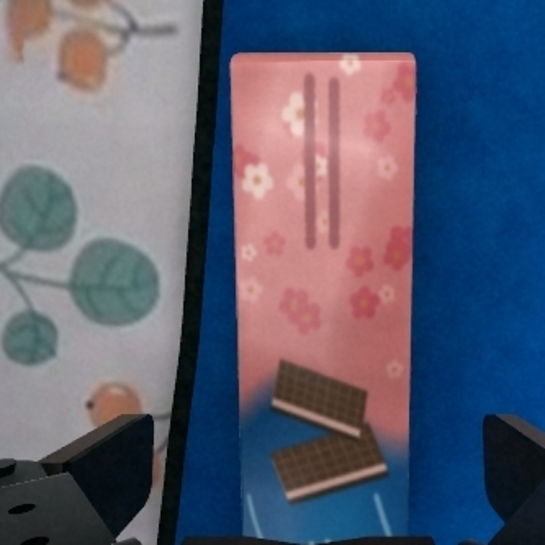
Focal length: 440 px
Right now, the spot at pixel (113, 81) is 148 mm from the gripper tips.
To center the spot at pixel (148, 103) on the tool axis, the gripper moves 65 mm to the left and 113 mm up.
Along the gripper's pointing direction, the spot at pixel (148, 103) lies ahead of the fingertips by 37 mm.
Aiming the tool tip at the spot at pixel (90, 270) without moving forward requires 90 mm to the left and 51 mm up.
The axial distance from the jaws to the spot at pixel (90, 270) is 49 mm.
